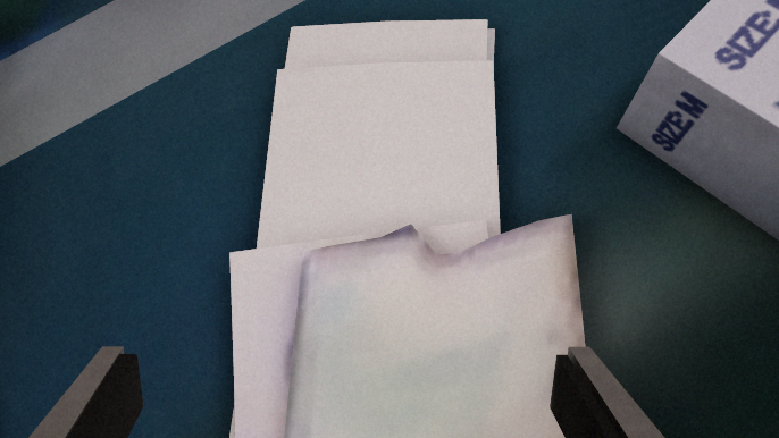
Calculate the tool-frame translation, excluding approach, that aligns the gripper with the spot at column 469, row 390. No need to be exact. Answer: Move the gripper 3 centimeters right and 3 centimeters down.
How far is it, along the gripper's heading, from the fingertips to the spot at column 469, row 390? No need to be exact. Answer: Looks like 4 centimeters.
